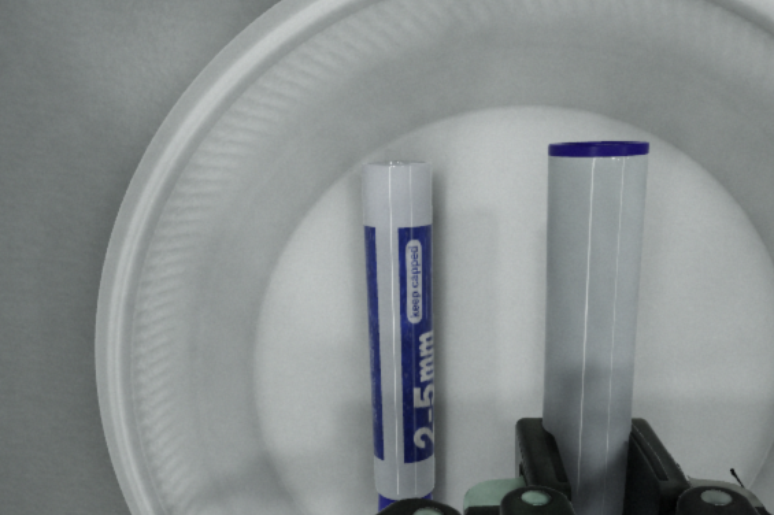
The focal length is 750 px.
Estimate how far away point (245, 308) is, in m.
0.210
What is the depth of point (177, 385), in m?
0.204
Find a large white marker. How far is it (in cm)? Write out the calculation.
Location: (592, 186)
Opposite edges: (544, 356), (635, 359)
Apparent span = √((635 − 544)² + (359 − 356)²) = 91 px
Actual span ≈ 1.8 cm
Distance from the camera = focal length × actual span / apparent span = 750 × 1.8 / 91 = 14.8 cm
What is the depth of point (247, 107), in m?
0.175
